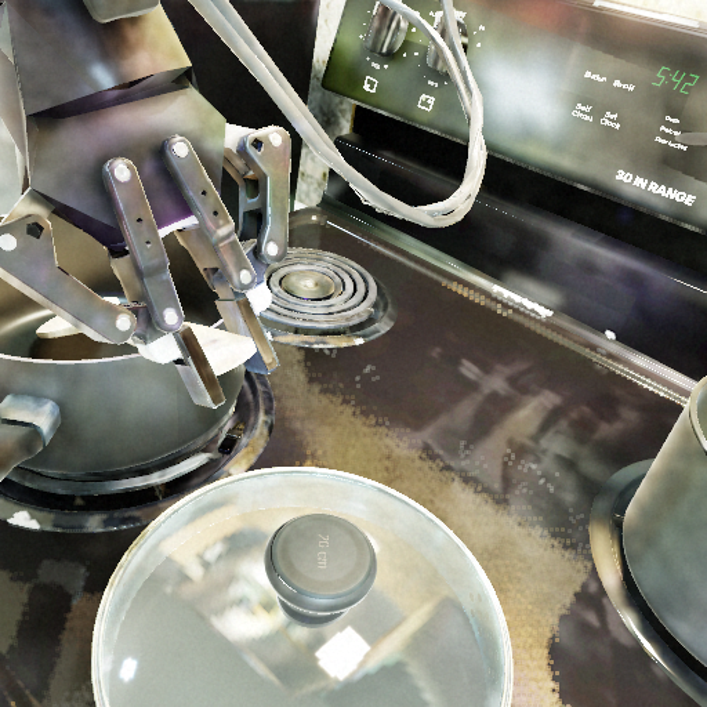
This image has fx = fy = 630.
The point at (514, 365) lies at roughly 58.9 centimeters from the camera.
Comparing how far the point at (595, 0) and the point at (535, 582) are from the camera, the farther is the point at (595, 0).
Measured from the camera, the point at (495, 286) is 69.2 centimeters away.
